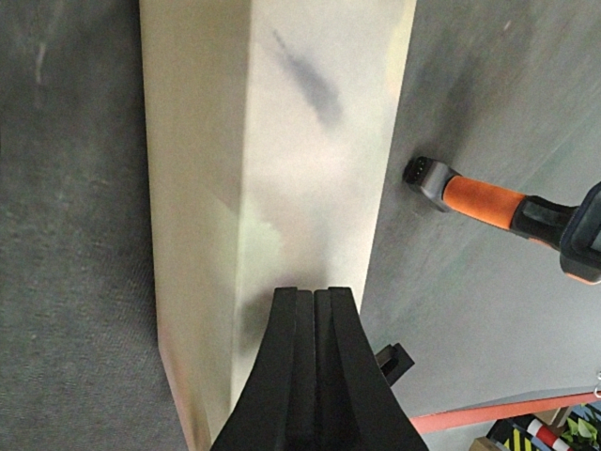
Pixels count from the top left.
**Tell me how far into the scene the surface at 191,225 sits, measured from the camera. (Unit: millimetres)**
156 mm

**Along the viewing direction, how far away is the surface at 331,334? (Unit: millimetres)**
104 mm

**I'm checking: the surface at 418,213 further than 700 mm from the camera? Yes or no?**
no

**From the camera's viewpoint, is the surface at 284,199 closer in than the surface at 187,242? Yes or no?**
yes

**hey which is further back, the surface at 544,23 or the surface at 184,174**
the surface at 544,23

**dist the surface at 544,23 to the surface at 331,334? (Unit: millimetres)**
465 mm

